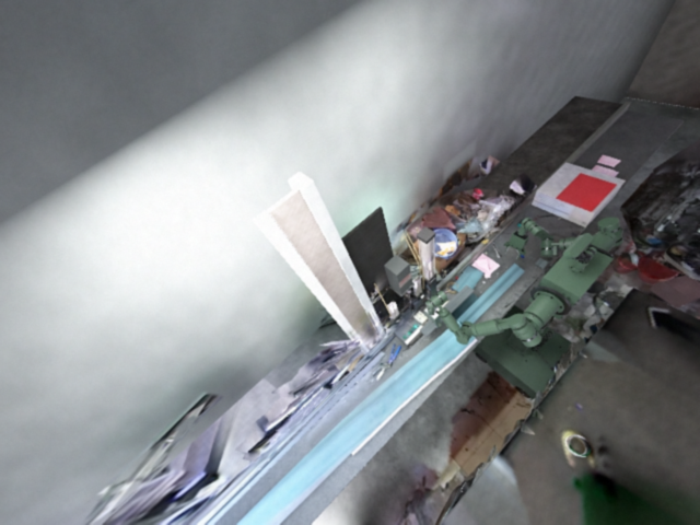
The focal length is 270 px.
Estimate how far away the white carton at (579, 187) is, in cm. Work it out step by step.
True size ≈ 45.2 cm
Edges: (566, 219), (587, 169)
Size in pixels = √((587 - 566)² + (219 - 169)²) = 54 px
Distance from the camera = focal length · true size / size in pixels = 270 · 45.2 / 54 = 226.0 cm
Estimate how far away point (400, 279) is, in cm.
151.2
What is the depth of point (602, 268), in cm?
134.5
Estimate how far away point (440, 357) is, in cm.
179.6
